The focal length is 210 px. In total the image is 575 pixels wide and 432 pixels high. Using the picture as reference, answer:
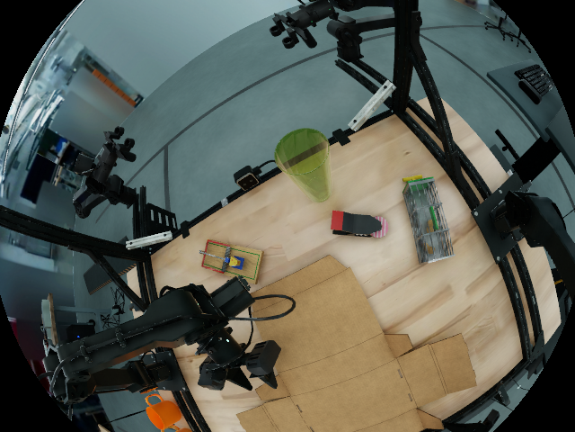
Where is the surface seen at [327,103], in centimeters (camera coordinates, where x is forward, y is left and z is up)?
(154.2, -34.0, 95.8)

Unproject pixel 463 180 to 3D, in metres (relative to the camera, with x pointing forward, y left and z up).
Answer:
(0.320, -0.374, 0.076)

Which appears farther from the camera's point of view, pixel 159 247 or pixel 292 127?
pixel 292 127

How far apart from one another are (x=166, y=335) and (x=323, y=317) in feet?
0.924

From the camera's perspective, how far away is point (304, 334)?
1.186 ft

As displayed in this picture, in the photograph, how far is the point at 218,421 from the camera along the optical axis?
34.1 cm

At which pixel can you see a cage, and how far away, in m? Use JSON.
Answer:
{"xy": [417, 202], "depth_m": 0.364}

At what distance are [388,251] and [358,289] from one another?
3.67 inches

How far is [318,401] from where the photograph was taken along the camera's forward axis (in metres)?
0.305

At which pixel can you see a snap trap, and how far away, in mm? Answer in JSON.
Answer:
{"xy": [216, 251], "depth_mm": 469}

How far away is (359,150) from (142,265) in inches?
29.17

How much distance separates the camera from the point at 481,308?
25.7 centimetres

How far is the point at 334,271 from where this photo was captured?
14.94 inches

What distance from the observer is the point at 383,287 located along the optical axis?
347mm

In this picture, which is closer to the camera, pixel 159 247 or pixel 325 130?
pixel 159 247

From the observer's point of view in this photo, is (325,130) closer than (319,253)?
No

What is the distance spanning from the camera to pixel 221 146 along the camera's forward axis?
69.68 inches

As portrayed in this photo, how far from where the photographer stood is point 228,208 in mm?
507

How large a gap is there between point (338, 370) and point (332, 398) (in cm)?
7.5

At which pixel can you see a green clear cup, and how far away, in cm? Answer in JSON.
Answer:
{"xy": [305, 167], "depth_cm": 40.6}

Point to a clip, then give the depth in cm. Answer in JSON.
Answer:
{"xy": [359, 224], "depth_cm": 37.3}

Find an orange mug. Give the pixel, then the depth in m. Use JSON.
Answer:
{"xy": [171, 416], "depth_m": 0.329}
